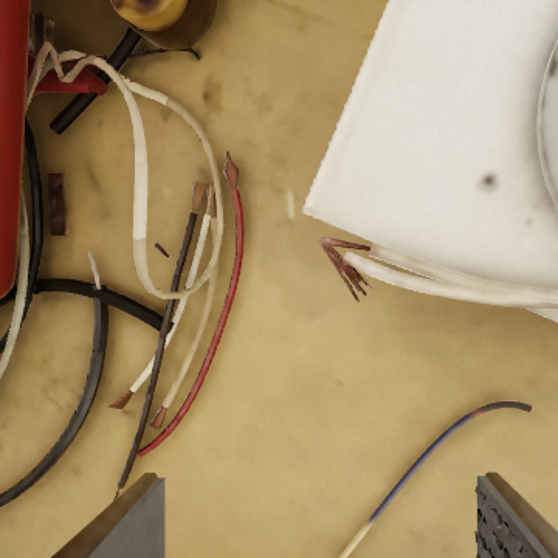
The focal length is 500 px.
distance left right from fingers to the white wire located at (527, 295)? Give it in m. 0.063 meters to the right.
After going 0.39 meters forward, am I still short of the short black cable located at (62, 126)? No.
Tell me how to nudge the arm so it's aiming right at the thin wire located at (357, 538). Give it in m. 0.019 meters to the right, then 0.083 meters down.
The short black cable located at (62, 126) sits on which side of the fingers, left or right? Left.
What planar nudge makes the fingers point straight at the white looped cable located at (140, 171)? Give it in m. 0.087 meters to the left, then 0.117 meters up.
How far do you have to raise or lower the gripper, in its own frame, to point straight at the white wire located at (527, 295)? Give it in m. 0.060 meters up.
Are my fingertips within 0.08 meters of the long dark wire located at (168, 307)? No.
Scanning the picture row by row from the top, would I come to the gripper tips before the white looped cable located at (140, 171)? No.
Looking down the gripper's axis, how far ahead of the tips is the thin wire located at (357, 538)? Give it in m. 0.154 meters.
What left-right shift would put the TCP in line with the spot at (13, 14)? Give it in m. 0.152 meters to the left.
